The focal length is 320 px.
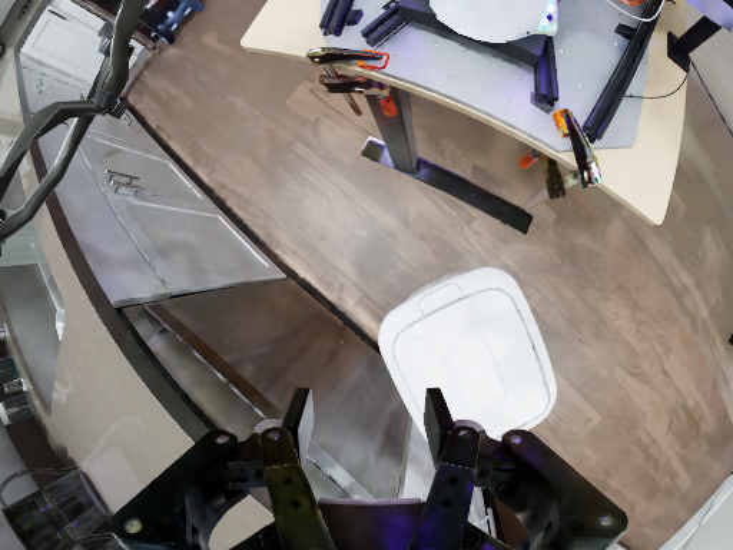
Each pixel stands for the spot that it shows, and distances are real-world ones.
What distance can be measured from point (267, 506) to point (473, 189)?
3.463 feet

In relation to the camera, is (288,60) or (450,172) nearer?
(450,172)

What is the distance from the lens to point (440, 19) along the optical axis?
280 mm

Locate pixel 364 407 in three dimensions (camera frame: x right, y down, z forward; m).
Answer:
(-0.005, 0.330, 0.750)

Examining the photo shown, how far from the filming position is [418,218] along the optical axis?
3.829 ft

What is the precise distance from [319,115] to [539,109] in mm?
1093

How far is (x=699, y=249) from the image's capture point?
3.008ft

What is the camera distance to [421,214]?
1.164m

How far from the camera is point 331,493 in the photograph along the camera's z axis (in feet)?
1.432

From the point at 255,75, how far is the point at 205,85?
31.6cm

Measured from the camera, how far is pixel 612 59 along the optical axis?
0.924 feet

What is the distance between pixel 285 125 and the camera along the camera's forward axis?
1243mm

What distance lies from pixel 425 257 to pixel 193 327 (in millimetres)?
849

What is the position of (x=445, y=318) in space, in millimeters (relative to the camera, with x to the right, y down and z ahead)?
(152, 83, 592)

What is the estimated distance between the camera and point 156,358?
422 mm

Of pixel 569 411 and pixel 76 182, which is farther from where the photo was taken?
pixel 569 411

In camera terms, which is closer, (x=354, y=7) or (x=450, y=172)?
(x=354, y=7)
